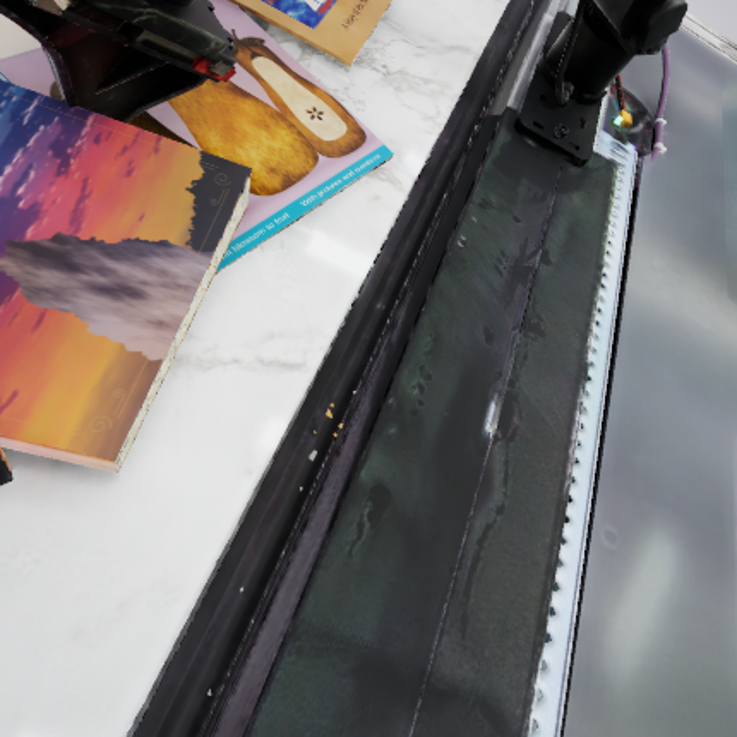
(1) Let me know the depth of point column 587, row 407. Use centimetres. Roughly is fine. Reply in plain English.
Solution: Around 33 cm.
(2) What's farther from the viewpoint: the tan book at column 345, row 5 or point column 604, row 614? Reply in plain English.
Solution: The tan book at column 345, row 5, I'd say.
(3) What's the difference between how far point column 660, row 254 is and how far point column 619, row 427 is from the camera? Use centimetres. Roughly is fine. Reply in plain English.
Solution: Just about 6 cm.
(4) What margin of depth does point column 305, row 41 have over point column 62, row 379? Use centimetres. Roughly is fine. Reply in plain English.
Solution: Point column 305, row 41 is 12 cm farther back.
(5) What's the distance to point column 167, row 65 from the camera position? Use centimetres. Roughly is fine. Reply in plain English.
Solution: It's roughly 27 cm from the lens.
